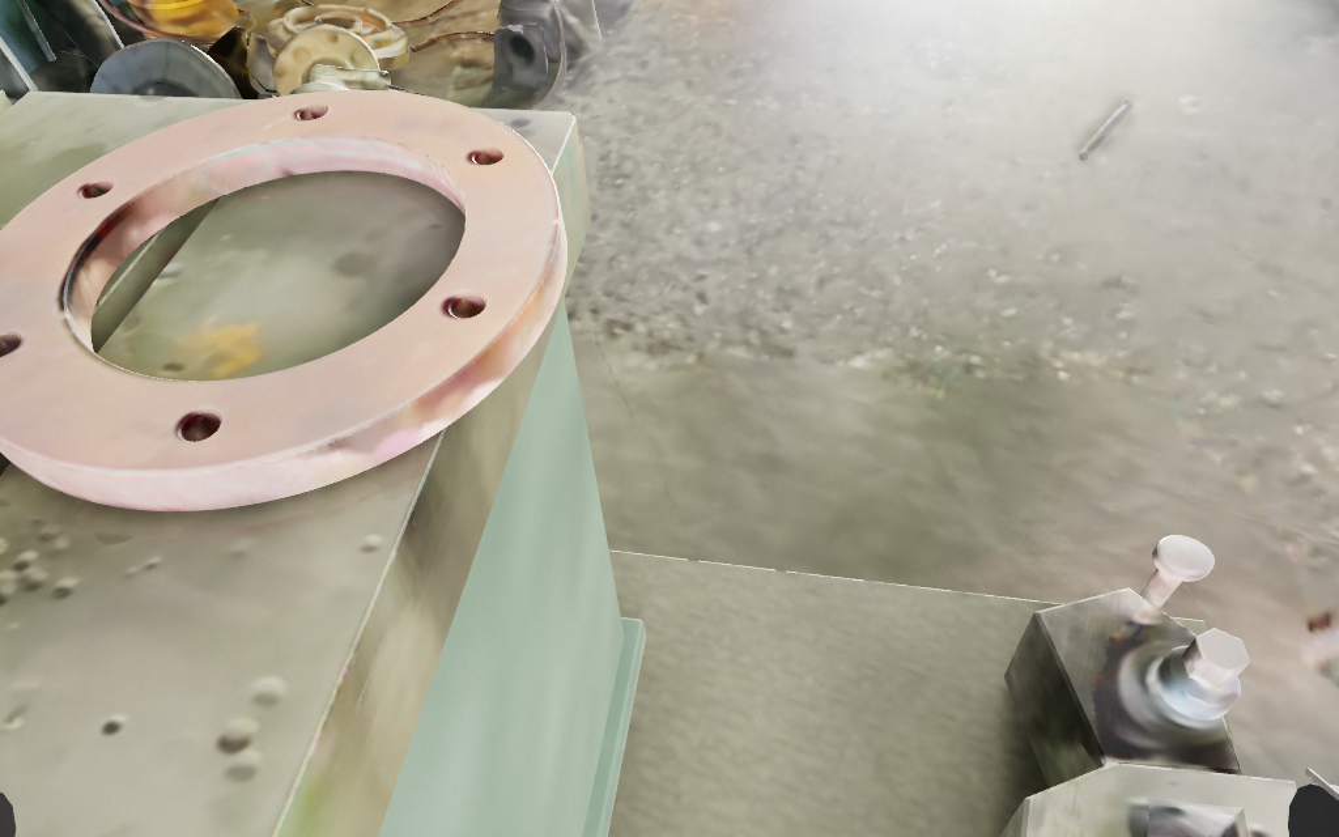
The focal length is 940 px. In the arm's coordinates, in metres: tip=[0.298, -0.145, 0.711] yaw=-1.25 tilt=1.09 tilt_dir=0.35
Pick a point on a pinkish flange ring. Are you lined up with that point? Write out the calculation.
Pinkish flange ring: at (151, 447)
Spot straight below the gripper: below the picture
Offset right in the picture ≈ -0.198 m
Offset up in the picture ≈ 0.186 m
Picture right, in the arm's axes = (cos(yaw), sin(yaw)) = (cos(-1.25), sin(-1.25)) = (0.315, -0.949)
Picture up, in the arm's axes = (-sin(yaw), cos(yaw)) = (0.949, 0.315)
Move = offset right × picture right + offset up × picture up = -0.198 × (0.315, -0.949) + 0.186 × (0.949, 0.315) = (0.114, 0.246) m
New position = tip + move = (0.298, -0.145) + (0.114, 0.246) = (0.412, 0.101) m
Length of the move = √(0.114² + 0.246²) = 0.271 m
Lined up (within 0.02 m)? 0.271 ≥ 0.02, so no
